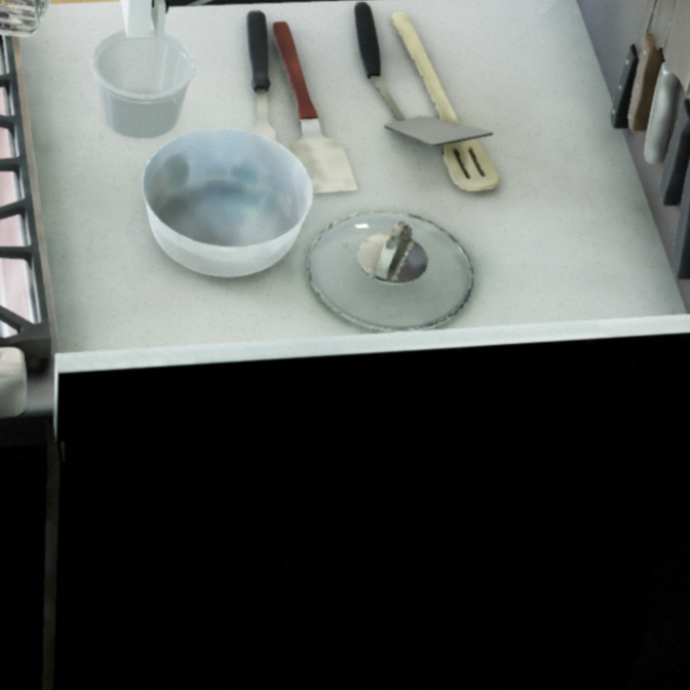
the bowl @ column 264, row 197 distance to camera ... 8 feet
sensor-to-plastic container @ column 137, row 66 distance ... 8 feet
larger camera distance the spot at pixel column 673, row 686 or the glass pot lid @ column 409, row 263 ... the spot at pixel column 673, row 686
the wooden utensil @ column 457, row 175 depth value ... 8 feet
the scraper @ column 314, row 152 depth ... 8 feet
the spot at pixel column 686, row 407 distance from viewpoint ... 8 feet
